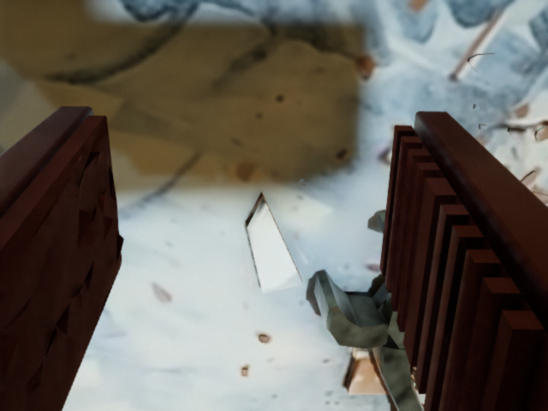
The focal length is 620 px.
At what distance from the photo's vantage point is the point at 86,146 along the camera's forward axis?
6.6 centimetres

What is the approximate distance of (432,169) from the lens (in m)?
0.062

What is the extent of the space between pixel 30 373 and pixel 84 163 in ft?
0.077

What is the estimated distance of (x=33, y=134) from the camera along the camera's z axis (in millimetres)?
66

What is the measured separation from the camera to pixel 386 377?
0.721 ft

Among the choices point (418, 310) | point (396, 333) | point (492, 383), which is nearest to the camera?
point (492, 383)

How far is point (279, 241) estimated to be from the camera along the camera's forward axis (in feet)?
0.673

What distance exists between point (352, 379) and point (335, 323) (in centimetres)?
4.6

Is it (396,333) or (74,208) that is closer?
(74,208)

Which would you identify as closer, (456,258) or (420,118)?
(456,258)

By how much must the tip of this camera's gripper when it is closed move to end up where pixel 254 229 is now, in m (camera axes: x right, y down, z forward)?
(-0.004, 0.009, 0.122)

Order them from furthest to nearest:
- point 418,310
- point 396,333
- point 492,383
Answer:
point 396,333 > point 418,310 > point 492,383

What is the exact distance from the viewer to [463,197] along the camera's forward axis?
5.8cm

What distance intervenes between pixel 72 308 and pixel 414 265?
0.035m

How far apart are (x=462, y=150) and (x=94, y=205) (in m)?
0.040

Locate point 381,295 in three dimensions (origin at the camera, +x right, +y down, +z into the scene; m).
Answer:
(0.037, 0.031, 0.216)

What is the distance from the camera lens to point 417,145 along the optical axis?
70 mm

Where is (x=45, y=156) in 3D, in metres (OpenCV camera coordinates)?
(-0.022, -0.005, 0.061)

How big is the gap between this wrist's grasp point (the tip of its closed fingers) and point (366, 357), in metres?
0.166

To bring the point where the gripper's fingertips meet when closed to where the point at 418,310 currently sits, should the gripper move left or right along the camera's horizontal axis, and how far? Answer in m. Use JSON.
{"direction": "right", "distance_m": 0.017}

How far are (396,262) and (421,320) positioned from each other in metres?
0.012

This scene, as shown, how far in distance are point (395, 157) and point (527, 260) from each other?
0.032 m

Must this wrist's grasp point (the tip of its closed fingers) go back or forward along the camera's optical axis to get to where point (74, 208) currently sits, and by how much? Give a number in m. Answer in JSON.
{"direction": "back", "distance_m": 0.019}

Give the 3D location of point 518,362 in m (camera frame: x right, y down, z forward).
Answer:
(0.016, 0.010, 0.040)

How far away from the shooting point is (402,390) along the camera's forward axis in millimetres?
223

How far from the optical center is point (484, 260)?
0.152ft
